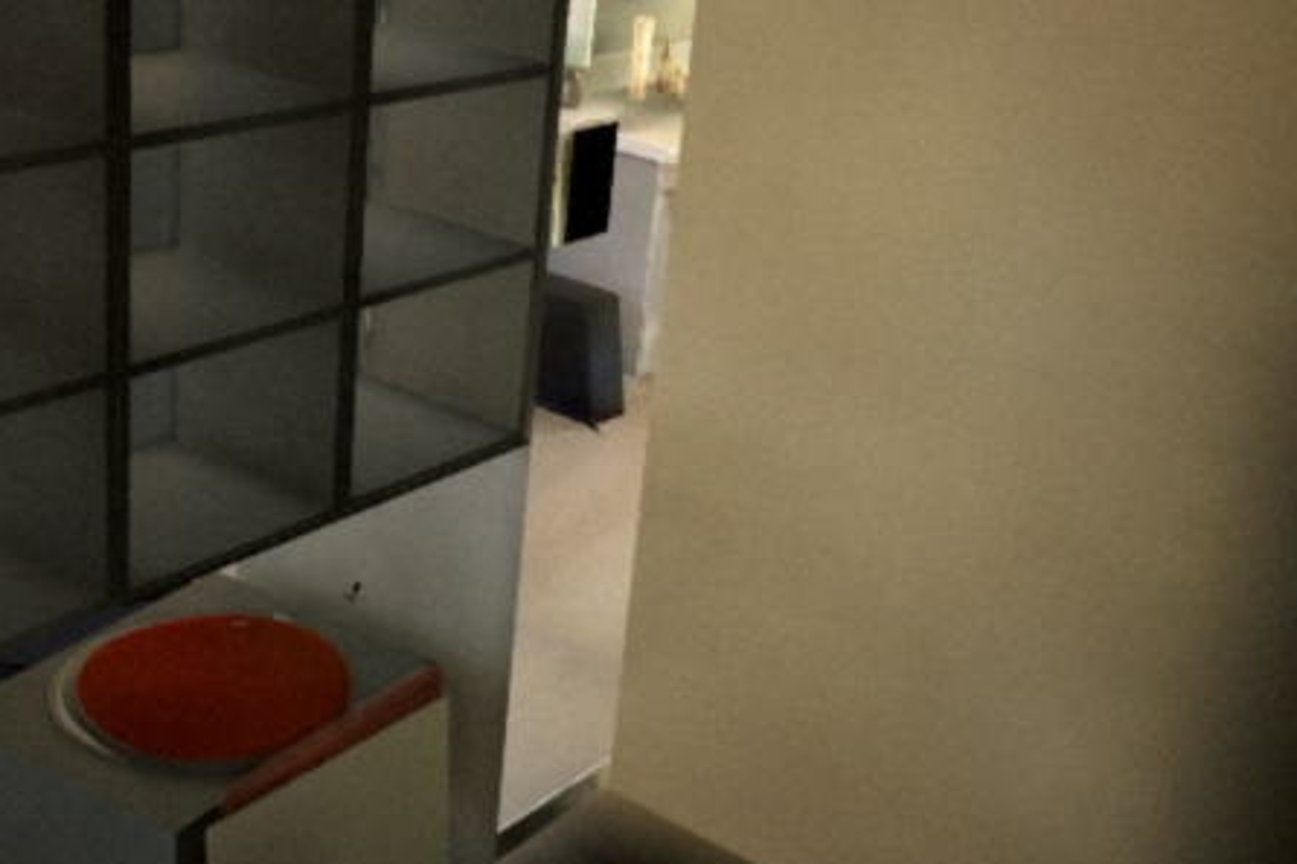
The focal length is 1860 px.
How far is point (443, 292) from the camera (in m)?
2.606
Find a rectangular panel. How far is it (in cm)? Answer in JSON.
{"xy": [303, 856], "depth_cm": 248.5}
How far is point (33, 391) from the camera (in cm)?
187.8
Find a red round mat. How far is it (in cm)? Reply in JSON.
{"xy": [219, 682], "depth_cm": 262.5}
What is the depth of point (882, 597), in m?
3.722
